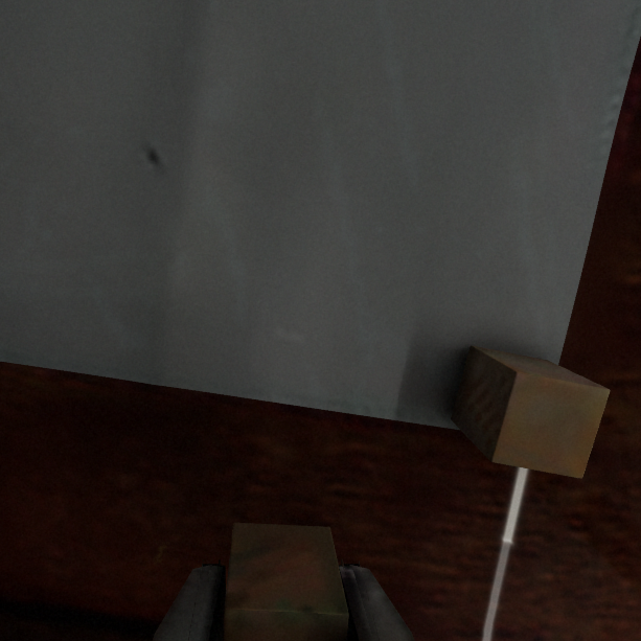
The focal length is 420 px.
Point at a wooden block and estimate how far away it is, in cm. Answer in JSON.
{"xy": [295, 570], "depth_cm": 11.2}
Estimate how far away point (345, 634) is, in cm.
10.1
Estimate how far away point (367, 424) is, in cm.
16.1
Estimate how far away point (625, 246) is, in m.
0.152
